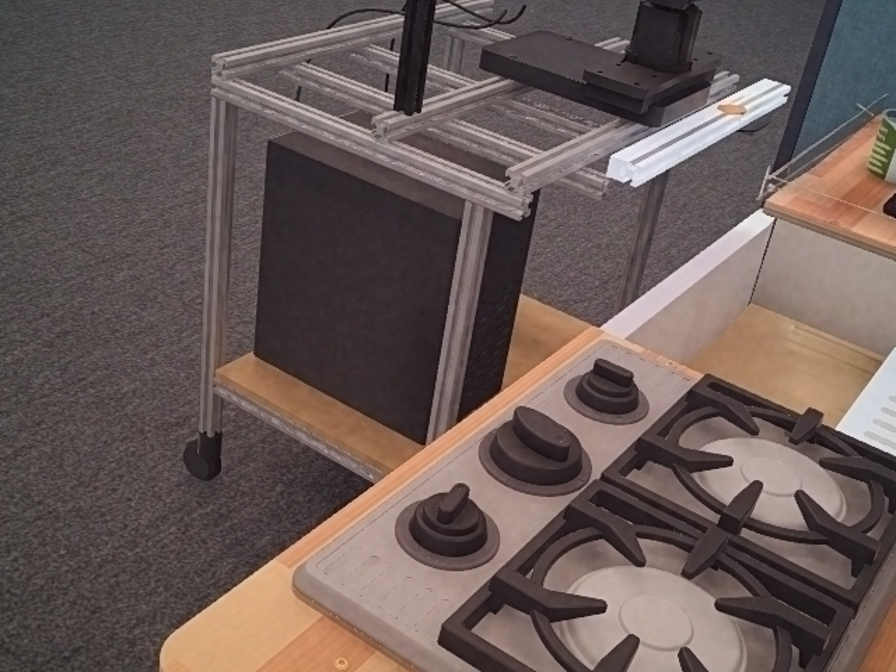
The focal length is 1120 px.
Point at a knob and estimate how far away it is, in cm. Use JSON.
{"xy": [529, 443], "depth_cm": 55.4}
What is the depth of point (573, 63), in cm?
116.0
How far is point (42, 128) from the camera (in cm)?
220.5
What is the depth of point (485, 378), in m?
1.237
